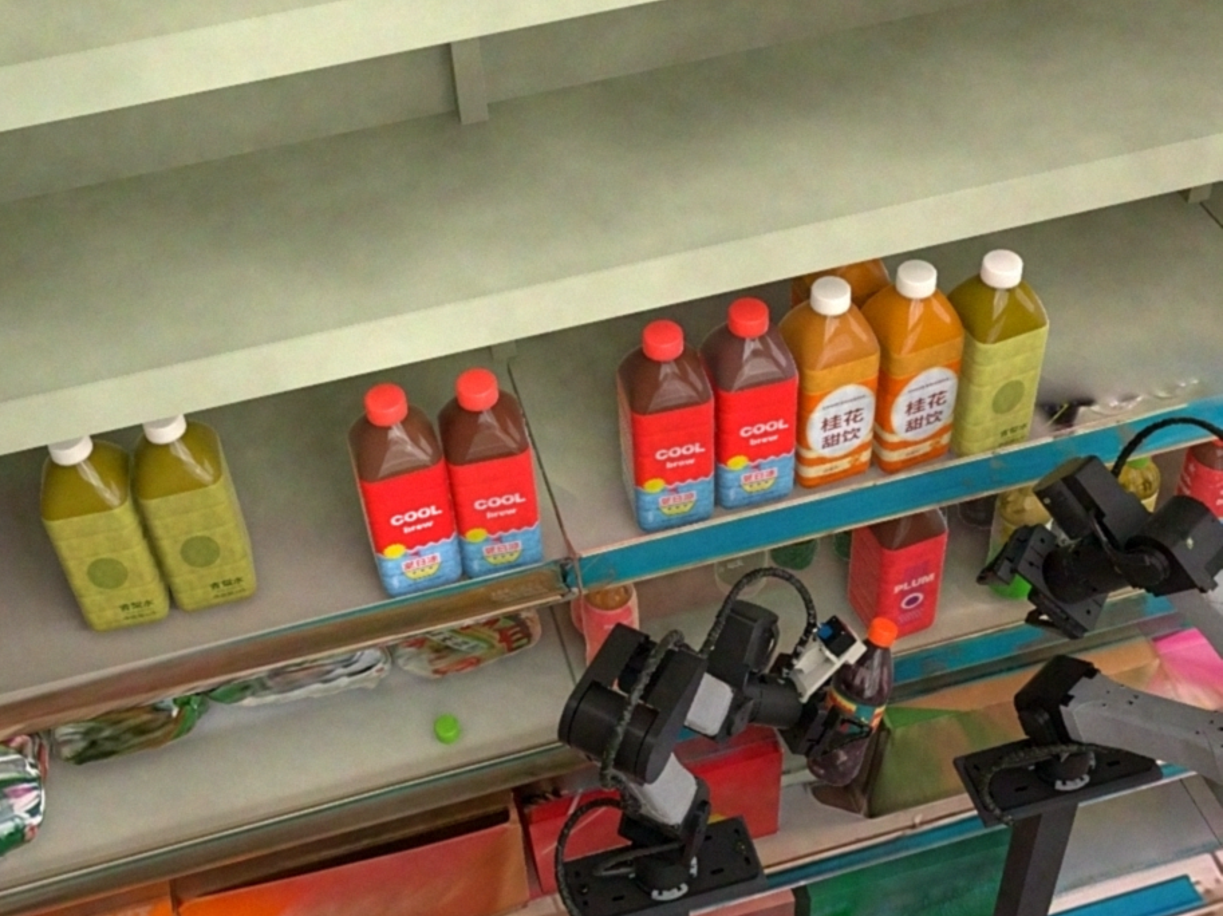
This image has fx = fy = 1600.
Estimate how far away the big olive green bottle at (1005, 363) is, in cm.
165.9
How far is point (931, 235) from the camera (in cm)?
153.6
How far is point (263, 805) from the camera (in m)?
1.847
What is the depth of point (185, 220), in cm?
159.5
